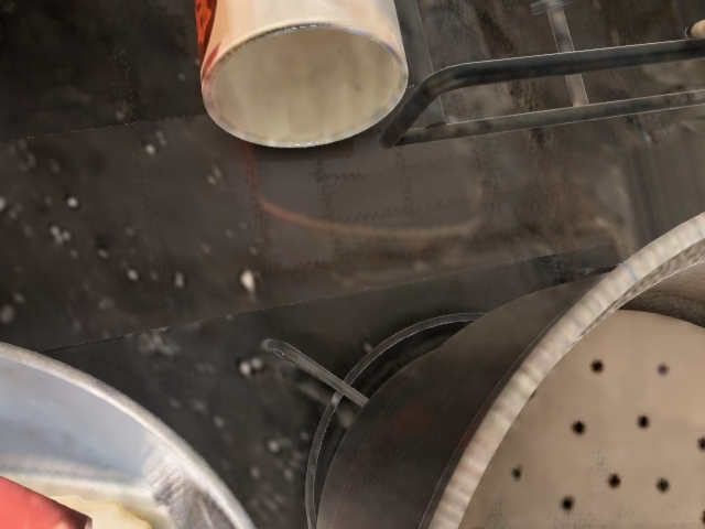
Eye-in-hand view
Input: i need the depth for pixel <266, 104>
Output: 0.35 m
Input: i need the depth for the grate seen at <340, 386>
Output: 0.30 m
Input: i need the depth for the wire dish rack seen at <432, 118>
Output: 0.20 m
